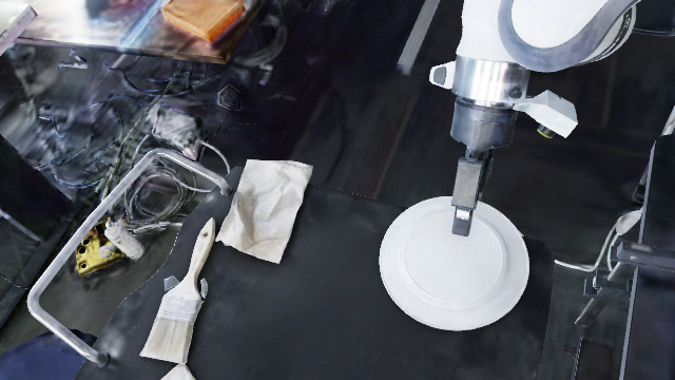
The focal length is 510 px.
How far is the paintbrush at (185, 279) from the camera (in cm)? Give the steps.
True size: about 17.8 cm
Edge pixels: (162, 359), (199, 233)
Apparent size = sqrt((199 - 162)^2 + (359 - 233)^2) = 131 px
Distance from the camera = focal length * true size / apparent size = 510 * 17.8 / 131 = 69.3 cm
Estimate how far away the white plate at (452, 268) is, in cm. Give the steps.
True size: about 19.0 cm
Edge pixels: (379, 263), (529, 263)
Apparent size = 529 - 379 = 150 px
Distance from the camera = focal length * true size / apparent size = 510 * 19.0 / 150 = 64.6 cm
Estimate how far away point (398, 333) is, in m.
0.63
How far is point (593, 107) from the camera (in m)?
1.65
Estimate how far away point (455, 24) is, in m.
1.96
